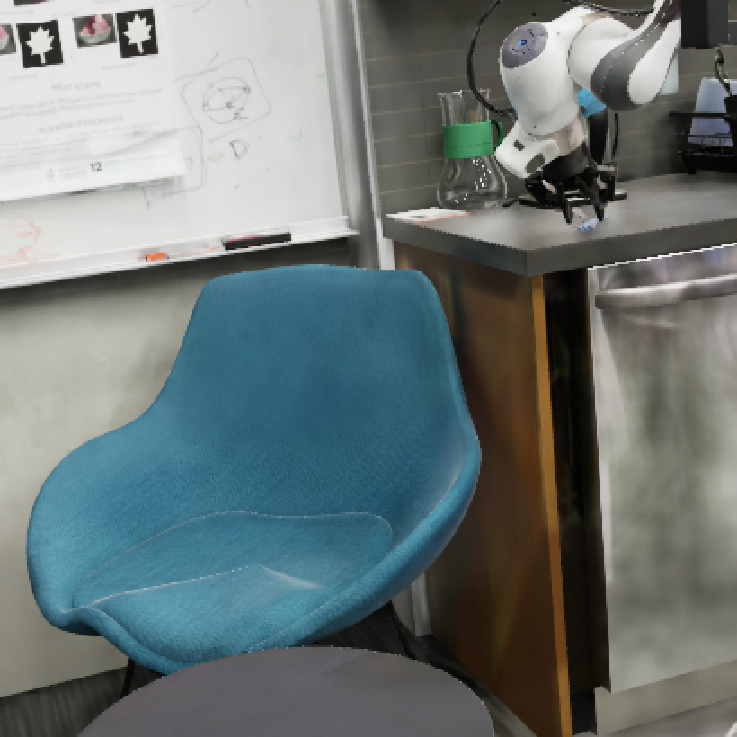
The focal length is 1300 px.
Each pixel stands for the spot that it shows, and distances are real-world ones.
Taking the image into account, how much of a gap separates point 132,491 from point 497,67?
1047mm

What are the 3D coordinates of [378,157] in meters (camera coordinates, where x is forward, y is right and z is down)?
(2.444, 0.018, -0.392)

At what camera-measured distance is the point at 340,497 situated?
7.563 feet

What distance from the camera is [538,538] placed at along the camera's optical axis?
207.8cm

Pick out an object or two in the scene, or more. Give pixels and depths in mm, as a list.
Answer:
- dishwasher door (687,452): 2059 mm
- lounge chair (272,412): 2390 mm
- glass coffee carafe (479,182): 2387 mm

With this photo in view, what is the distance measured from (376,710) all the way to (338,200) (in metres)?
1.292

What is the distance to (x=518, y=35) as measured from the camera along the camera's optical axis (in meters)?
1.758

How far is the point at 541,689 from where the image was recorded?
2.168 m

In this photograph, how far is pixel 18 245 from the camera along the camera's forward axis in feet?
7.871

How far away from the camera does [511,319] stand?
203.4 centimetres

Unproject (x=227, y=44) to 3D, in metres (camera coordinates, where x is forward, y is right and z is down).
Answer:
(2.462, -0.264, -0.605)

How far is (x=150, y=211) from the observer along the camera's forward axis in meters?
2.469

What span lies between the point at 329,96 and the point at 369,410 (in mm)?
644

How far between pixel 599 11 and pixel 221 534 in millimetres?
1066

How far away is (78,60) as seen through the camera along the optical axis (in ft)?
7.724
